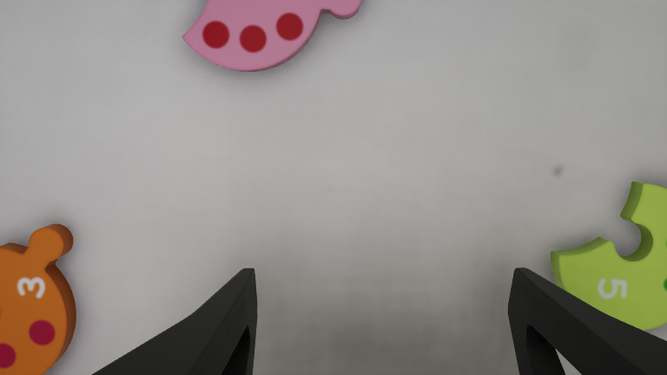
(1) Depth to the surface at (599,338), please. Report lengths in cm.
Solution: 10.8 centimetres
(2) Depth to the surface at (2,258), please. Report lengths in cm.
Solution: 20.3 centimetres
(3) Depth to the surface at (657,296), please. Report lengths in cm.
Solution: 20.4 centimetres
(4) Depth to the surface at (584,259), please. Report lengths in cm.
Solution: 20.3 centimetres
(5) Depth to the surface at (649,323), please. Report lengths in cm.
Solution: 20.5 centimetres
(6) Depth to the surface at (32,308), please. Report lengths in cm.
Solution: 20.5 centimetres
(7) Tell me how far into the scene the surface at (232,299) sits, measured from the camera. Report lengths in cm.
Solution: 12.8 centimetres
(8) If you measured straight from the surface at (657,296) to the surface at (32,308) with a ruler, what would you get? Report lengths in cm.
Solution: 20.5 centimetres
